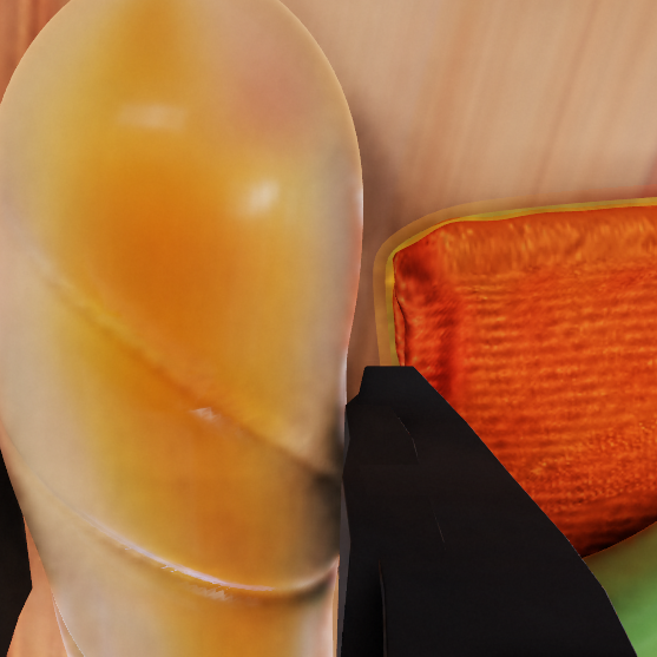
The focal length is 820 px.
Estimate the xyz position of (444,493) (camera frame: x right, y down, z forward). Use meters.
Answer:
(0.009, 0.013, 0.063)

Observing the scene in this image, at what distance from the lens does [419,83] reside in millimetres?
98

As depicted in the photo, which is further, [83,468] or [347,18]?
[347,18]

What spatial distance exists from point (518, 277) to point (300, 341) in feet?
0.14

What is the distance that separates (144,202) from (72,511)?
30 millimetres

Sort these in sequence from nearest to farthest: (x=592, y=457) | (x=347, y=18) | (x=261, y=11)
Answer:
(x=261, y=11) → (x=347, y=18) → (x=592, y=457)

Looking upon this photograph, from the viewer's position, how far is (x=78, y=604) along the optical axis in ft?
0.25

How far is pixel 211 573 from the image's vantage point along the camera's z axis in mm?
73

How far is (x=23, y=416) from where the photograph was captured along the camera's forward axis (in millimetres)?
67

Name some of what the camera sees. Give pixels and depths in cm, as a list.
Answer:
- toy bread roll (204,210): 5.6 cm

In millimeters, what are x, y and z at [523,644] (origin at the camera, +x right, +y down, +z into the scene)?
(12, 19, 50)

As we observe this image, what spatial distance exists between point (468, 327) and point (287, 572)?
0.138 ft

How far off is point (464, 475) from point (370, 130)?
0.05 meters

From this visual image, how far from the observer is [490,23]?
0.10 meters

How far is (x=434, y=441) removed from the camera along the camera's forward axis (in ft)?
0.24

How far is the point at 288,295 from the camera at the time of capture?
62mm

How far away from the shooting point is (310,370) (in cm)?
6.7

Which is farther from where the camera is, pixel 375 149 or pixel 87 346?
pixel 375 149
